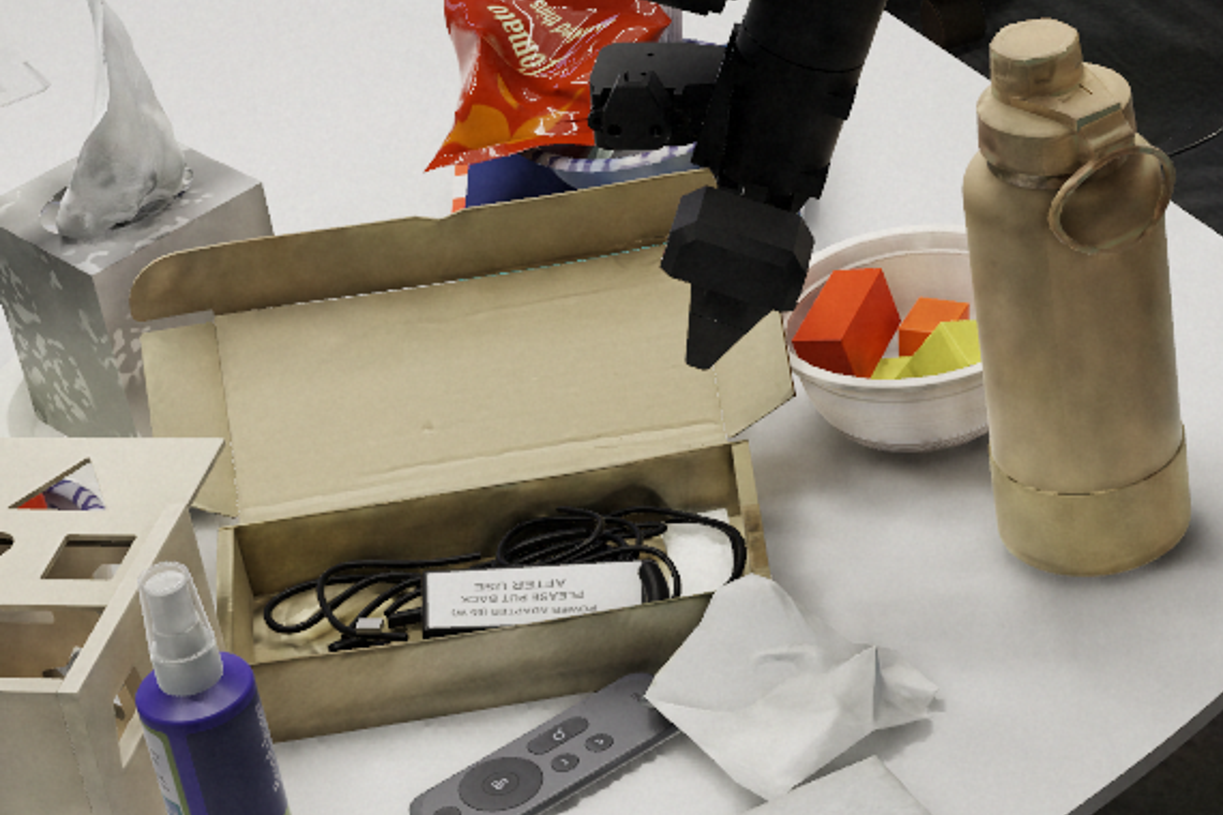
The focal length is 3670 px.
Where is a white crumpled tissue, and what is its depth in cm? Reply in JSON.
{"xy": [739, 670], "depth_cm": 169.2}
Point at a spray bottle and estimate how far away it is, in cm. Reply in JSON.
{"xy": [243, 805], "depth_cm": 155.3}
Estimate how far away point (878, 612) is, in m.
1.75
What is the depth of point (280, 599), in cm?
181.0
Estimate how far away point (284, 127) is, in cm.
224.4
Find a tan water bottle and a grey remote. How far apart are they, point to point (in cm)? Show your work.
Tan water bottle: pixel (1067, 312), depth ≈ 165.9 cm
Grey remote: pixel (546, 775), depth ≈ 167.0 cm
Offset across the image ≈ 31.6 cm
Depth offset = 167.0 - 165.9 = 1.1 cm
Straight-line distance = sqrt(offset across the image^2 + depth offset^2) = sqrt(31.6^2 + 1.1^2) = 31.6 cm
